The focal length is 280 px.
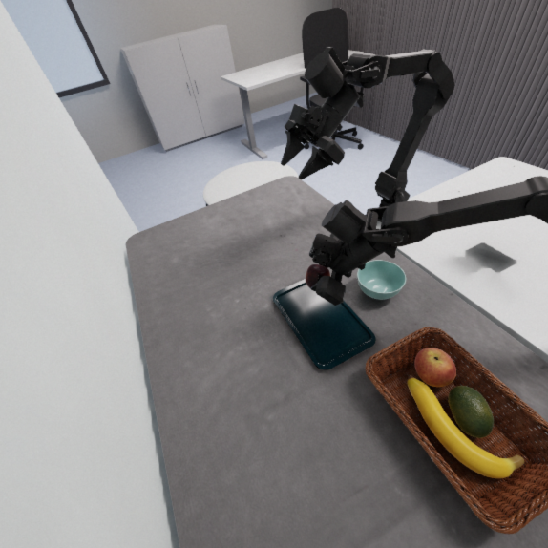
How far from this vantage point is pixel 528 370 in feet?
1.95

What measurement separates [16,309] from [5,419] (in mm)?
153

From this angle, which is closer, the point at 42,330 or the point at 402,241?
the point at 42,330

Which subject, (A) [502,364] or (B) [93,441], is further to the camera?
(A) [502,364]

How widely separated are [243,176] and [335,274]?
1.60 m

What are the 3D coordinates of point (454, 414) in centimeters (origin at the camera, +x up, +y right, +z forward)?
(-25.6, 32.7, 51.4)

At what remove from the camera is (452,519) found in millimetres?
450

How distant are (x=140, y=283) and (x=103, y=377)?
46.2 centimetres

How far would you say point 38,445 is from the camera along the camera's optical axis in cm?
30.3

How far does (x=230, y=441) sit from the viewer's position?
562 mm

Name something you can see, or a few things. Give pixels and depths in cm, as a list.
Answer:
- green avocado (481, 420): 48.2 cm
- mottled red fruit (442, 374): 53.2 cm
- yellow banana (432, 418): 50.9 cm
- dark teal rectangular slab (327, 342): 68.3 cm
- teal bowl (377, 284): 79.0 cm

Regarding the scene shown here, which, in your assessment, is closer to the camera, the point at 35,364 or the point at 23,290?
the point at 35,364

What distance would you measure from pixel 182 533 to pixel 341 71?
0.93 meters

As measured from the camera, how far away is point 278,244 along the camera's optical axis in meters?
0.97

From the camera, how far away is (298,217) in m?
1.06

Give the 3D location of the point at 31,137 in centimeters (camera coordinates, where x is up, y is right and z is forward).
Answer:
(34.8, -62.1, 69.4)

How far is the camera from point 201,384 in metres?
0.65

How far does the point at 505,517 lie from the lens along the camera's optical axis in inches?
16.04
